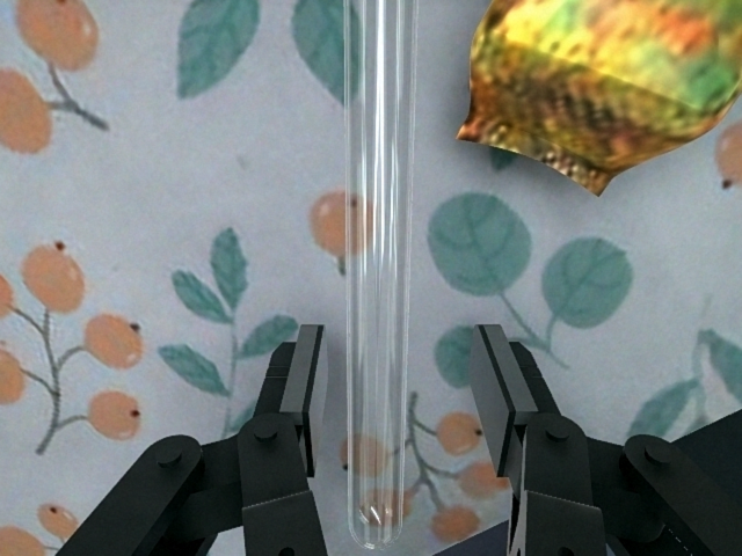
From the wrist camera, does pixel (697, 366) show up left or right of the gripper?
Answer:
right
Check whether the end effector's approach axis comes within 1.9 in of pixel (569, 141). Return a boolean.
Answer:
False
Compute the up-down displacement of the clear tube located at (385, 131) from the gripper's pointing axis in the tool frame. Measure in inches. Use signs: + is down.
Answer:
-2.4
